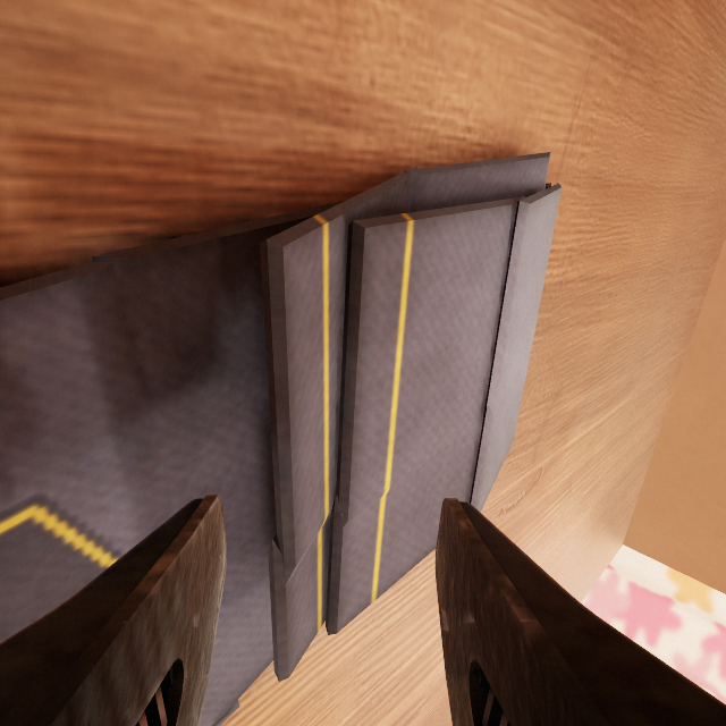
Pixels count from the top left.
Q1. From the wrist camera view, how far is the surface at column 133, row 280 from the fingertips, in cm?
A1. 5.6

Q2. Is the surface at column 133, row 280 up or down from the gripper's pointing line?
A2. up

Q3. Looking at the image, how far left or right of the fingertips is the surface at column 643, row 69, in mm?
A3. right: 145

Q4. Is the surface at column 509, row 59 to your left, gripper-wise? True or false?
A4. False

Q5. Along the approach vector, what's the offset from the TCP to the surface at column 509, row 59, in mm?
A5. 134

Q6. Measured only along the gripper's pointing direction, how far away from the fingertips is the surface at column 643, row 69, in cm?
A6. 22.8

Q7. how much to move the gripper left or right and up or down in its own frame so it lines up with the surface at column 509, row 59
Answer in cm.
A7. right: 5.6 / up: 7.2

